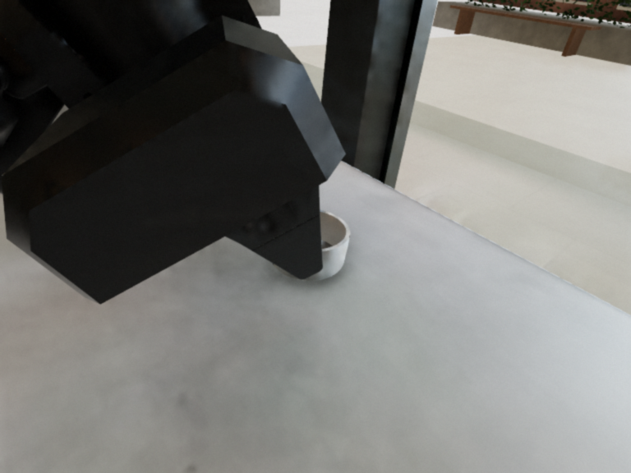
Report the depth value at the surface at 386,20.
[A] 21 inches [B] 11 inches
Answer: [B] 11 inches
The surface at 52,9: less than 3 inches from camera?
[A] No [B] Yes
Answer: [A] No
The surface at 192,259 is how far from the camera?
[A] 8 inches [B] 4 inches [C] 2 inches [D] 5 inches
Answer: [A] 8 inches
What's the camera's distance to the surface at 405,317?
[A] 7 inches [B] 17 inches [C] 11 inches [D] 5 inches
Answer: [A] 7 inches
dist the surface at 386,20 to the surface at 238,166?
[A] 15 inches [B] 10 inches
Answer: [B] 10 inches
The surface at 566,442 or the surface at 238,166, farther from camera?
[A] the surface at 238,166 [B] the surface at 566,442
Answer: [B] the surface at 566,442
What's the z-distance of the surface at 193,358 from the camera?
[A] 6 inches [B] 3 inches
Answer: [A] 6 inches
